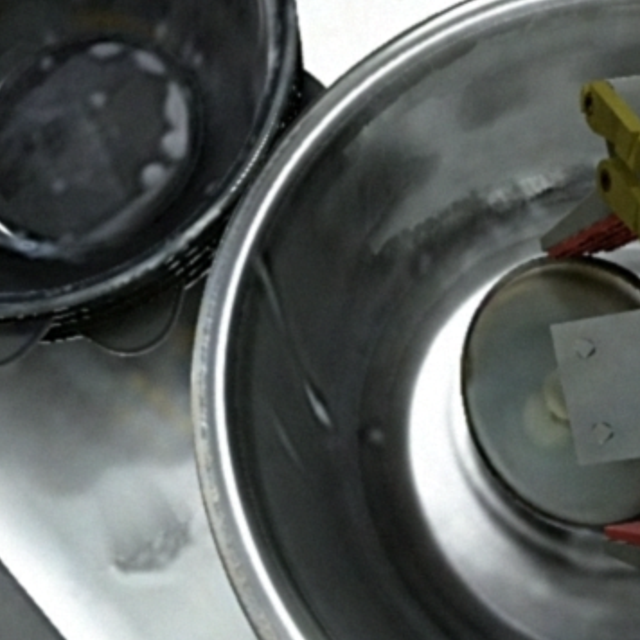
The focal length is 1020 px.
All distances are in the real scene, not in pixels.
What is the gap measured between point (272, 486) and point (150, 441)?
0.120m

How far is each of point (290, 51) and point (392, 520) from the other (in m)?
0.174

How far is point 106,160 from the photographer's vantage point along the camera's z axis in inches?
16.28

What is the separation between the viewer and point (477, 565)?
378 mm

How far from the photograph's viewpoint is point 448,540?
1.255 ft

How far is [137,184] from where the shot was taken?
16.10 inches

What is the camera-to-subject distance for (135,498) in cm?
41.1

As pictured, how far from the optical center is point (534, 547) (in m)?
0.378

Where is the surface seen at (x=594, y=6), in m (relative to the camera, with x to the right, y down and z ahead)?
(0.089, -0.102, 0.336)

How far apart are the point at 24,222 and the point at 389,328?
15.5cm

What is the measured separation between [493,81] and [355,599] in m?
0.181

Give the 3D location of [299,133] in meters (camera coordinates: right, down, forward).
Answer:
(-0.007, -0.061, 0.332)

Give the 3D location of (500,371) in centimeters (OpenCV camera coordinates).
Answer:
(5.9, 1.7, 34.7)

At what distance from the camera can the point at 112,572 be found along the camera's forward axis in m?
0.404

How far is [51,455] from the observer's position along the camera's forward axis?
42.0 centimetres

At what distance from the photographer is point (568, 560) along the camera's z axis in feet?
1.230
